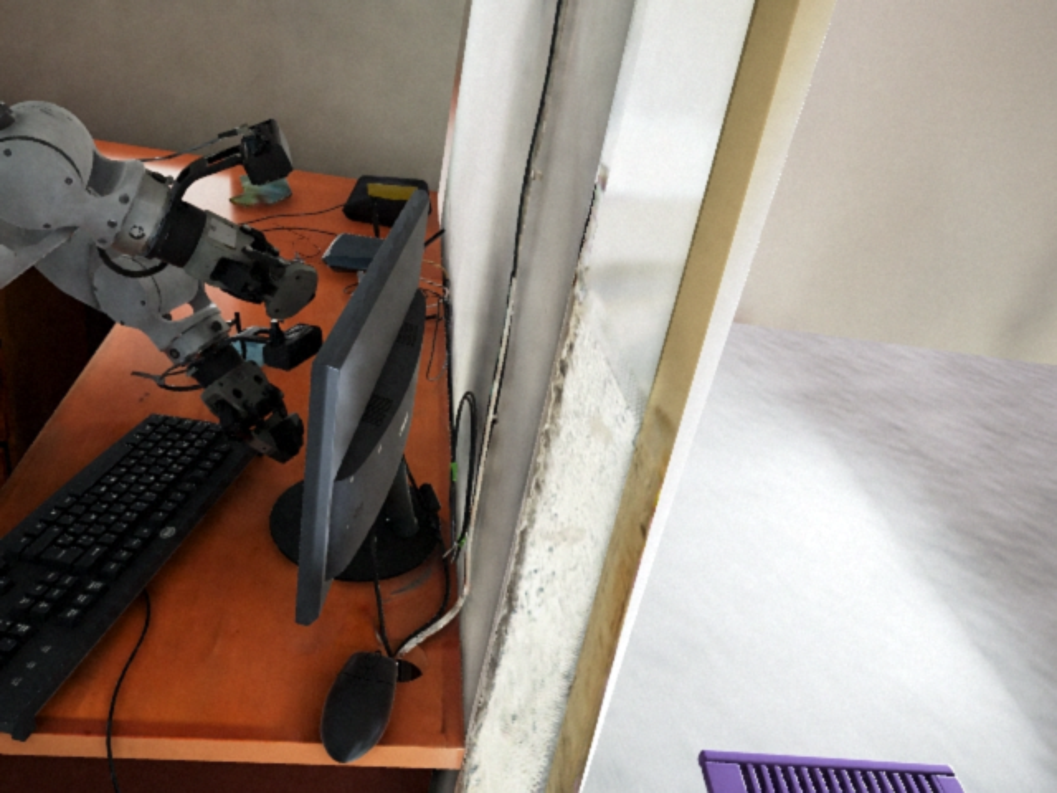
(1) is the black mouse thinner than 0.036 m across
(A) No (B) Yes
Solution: (A) No
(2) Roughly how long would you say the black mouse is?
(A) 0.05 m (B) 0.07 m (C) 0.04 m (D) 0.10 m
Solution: (D) 0.10 m
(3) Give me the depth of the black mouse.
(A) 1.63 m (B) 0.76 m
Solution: (B) 0.76 m
